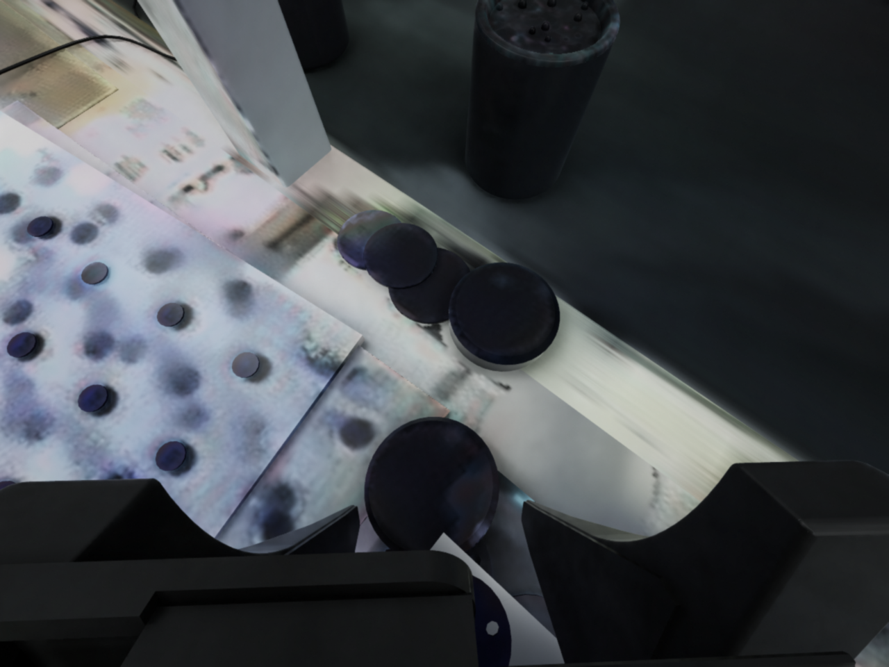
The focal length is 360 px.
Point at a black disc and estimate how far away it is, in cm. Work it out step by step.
Position in the image: (433, 462)
Edge pixels: (364, 482), (499, 486)
Size in the image = √((499 - 364)² + (486 - 482)²) = 135 px
Physical size ≈ 5.8 cm
Distance from the camera = focal length × physical size / size in the image = 360 × 5.8 / 135 = 15.5 cm
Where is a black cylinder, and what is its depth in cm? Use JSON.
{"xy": [527, 53], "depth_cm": 16.8}
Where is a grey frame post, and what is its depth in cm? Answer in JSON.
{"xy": [240, 34], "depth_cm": 16.2}
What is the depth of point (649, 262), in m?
0.244
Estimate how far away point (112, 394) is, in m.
0.177
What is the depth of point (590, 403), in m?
0.187
